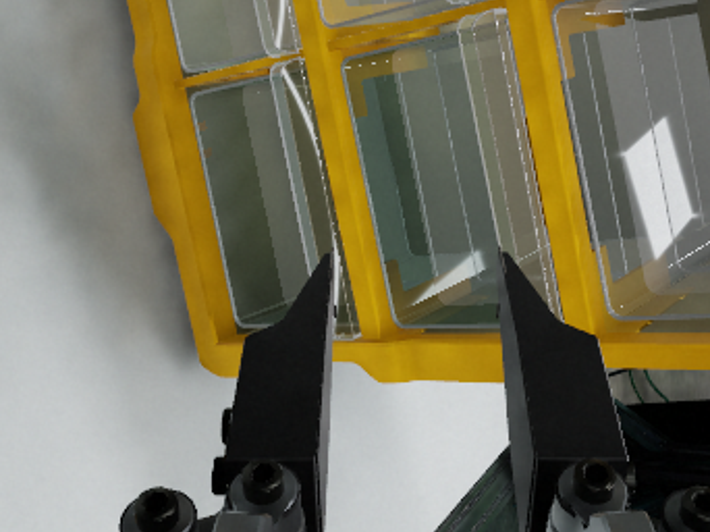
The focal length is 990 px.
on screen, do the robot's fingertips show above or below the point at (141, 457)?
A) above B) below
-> A) above
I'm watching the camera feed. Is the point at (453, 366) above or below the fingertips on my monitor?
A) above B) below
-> B) below
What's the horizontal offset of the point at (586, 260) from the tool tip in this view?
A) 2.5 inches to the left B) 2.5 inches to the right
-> B) 2.5 inches to the right
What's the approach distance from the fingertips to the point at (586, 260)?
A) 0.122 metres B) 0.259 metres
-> A) 0.122 metres
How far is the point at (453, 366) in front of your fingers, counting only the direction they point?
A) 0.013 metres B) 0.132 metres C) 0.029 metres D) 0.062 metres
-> B) 0.132 metres
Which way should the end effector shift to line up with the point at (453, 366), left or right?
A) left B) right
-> B) right
